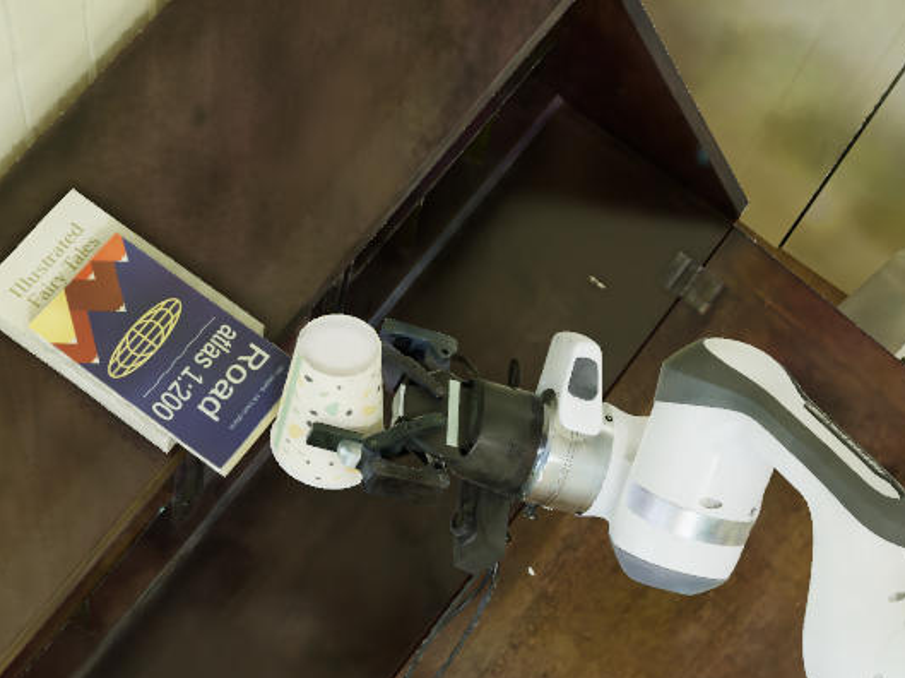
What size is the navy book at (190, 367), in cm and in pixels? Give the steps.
True size ~ 19.6 cm
Edge pixels: (73, 279), (268, 425)
Size in pixels = sqrt((268 - 73)**2 + (425 - 279)**2) = 244 px
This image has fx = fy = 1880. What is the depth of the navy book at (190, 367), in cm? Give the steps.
Distance = focal length * true size / size in pixels = 1880 * 19.6 / 244 = 151.0 cm
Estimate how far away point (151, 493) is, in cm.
149.7
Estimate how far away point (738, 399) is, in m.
1.285
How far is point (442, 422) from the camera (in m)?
1.376
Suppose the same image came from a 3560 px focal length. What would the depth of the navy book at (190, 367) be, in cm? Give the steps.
Distance = focal length * true size / size in pixels = 3560 * 19.6 / 244 = 286.0 cm
